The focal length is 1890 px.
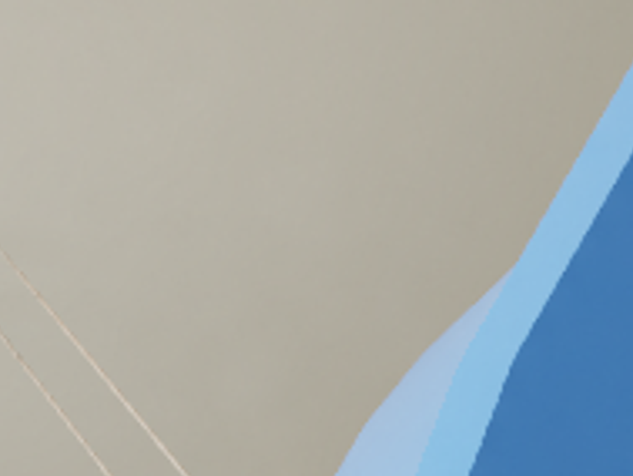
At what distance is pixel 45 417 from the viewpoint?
152.1 cm

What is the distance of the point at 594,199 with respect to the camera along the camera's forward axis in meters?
0.06

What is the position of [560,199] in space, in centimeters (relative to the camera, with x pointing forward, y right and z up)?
(6.1, 0.8, 0.1)

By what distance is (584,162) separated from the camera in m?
0.06

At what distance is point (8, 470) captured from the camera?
5.010ft

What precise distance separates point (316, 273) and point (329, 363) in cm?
9.7

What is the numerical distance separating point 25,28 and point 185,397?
1.243 feet

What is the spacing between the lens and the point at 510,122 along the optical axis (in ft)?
5.35

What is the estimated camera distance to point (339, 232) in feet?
5.22

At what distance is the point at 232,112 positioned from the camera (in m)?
1.48

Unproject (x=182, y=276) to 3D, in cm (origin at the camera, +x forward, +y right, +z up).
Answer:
(152.8, -10.9, -3.1)

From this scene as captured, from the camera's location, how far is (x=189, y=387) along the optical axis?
1.58m

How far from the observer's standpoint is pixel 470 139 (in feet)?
5.31

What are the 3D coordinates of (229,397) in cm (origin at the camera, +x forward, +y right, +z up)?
(161.1, -7.4, -13.6)
